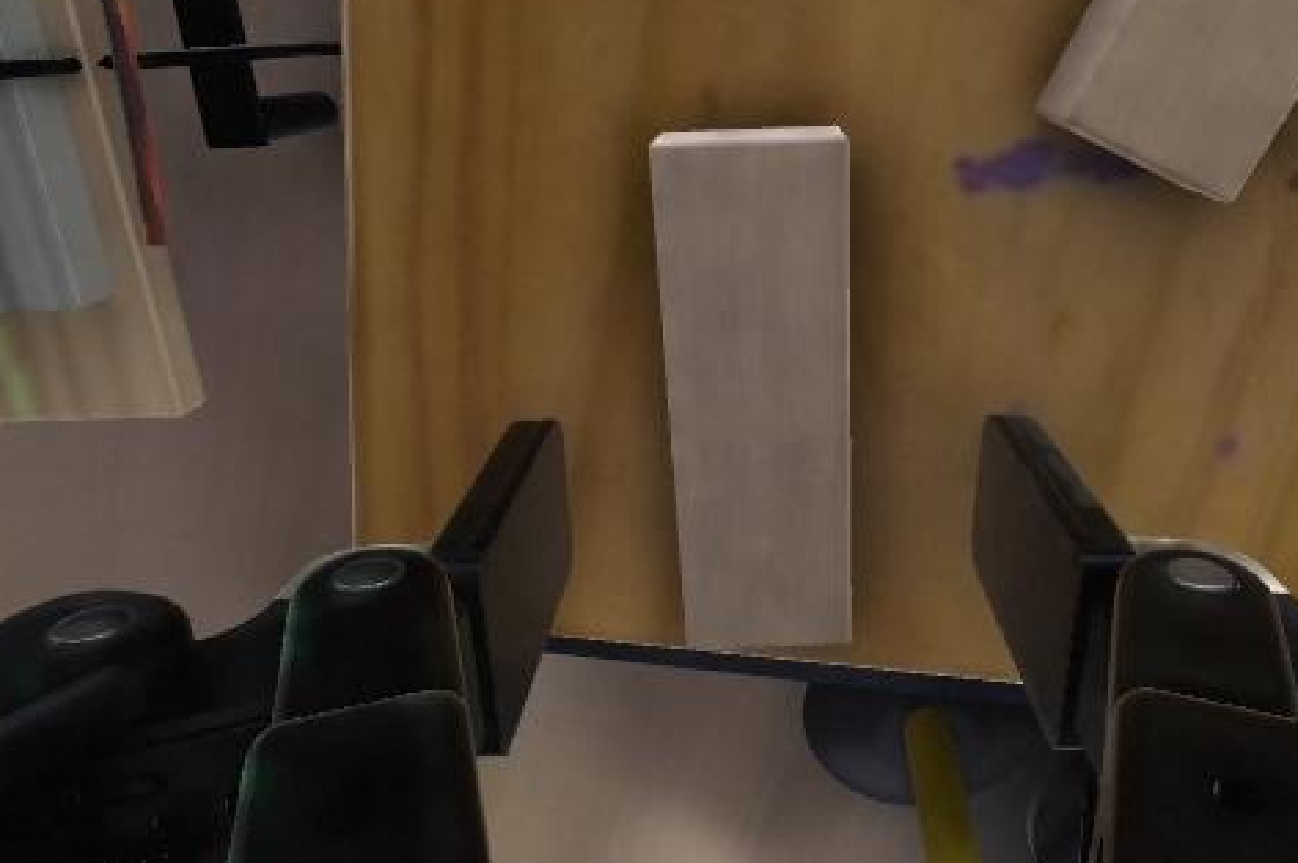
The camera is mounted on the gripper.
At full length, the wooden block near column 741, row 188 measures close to 7.5 cm.
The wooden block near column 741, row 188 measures 2.5 cm across.
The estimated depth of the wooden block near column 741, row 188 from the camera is 12.0 cm.
